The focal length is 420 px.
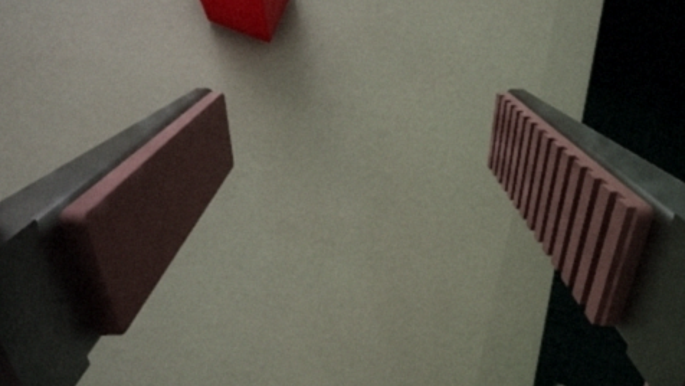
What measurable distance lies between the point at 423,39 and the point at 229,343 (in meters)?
0.174

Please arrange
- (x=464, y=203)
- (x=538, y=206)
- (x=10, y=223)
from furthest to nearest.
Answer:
(x=464, y=203) → (x=538, y=206) → (x=10, y=223)

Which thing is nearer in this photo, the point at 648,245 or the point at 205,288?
the point at 648,245

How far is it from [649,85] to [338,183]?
4.338ft

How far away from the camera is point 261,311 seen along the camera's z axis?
0.190 m

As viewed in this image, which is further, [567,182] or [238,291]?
[238,291]

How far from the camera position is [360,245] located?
0.198 m

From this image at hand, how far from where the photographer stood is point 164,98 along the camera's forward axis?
202mm

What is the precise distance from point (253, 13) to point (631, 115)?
1.262 m

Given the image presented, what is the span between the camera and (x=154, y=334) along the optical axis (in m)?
0.185

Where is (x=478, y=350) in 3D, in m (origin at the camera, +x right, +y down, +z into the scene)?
(0.063, 0.072, 0.195)

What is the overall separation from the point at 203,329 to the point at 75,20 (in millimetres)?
153

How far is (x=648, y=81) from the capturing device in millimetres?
1138

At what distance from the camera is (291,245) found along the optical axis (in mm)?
196

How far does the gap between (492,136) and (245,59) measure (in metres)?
0.145

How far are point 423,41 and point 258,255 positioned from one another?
137 millimetres

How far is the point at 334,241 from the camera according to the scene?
198 mm

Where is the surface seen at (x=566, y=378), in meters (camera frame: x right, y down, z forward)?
(0.525, 0.430, 0.981)

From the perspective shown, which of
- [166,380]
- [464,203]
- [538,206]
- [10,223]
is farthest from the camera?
[464,203]

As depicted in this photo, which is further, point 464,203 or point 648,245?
point 464,203

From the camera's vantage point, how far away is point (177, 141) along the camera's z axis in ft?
0.253

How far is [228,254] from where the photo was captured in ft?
0.633

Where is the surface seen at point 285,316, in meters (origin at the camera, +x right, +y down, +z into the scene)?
(-0.024, 0.053, 0.191)
